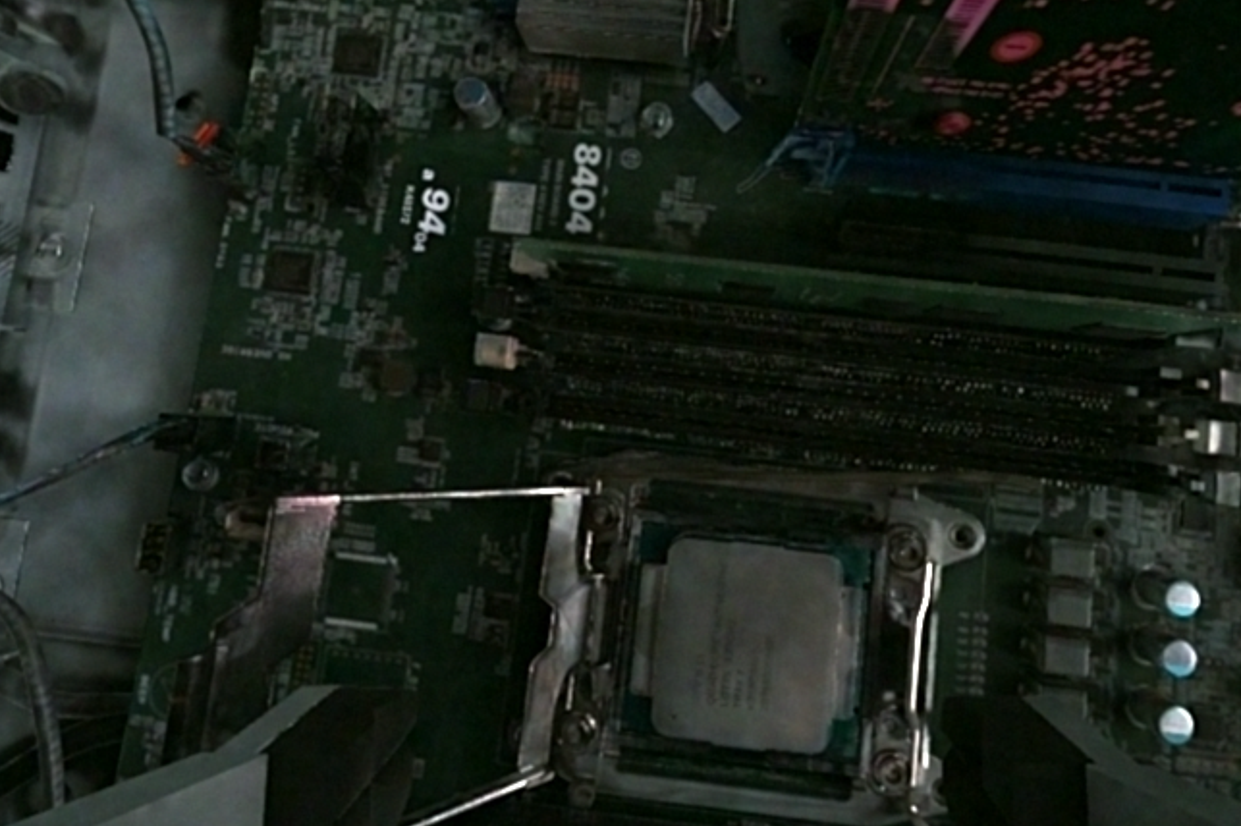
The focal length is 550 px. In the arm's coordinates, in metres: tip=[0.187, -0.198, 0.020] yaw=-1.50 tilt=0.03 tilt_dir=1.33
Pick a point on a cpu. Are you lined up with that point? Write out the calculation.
Cpu: at (689, 670)
Where the gripper would land: (685, 622)
Gap right in the picture ≈ 0.001 m
Gap up in the picture ≈ -0.011 m
Picture right, in the arm's axes = (cos(yaw), sin(yaw)) = (cos(-1.50), sin(-1.50)) = (0.071, -0.997)
Picture up, in the arm's axes = (-sin(yaw), cos(yaw)) = (0.997, 0.071)
Move = gap right × picture right + gap up × picture up = 0.001 × (0.071, -0.997) + (-0.011) × (0.997, 0.071) = (-0.011, -0.002) m
Goal = tip + move = (0.187, -0.198) + (-0.011, -0.002) = (0.176, -0.200) m
Length of the move = √((-0.011)² + (-0.002)²) = 0.011 m
Lined up (within 0.02 m)? 0.011 < 0.02, so yes
